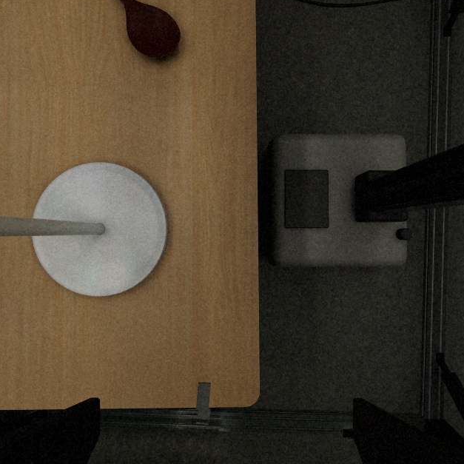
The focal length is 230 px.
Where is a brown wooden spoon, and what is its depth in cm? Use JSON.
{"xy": [142, 21], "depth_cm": 36.5}
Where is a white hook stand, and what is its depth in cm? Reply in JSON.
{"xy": [80, 237], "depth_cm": 35.9}
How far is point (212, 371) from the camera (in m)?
0.369
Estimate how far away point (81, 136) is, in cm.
37.3
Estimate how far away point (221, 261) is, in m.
0.371
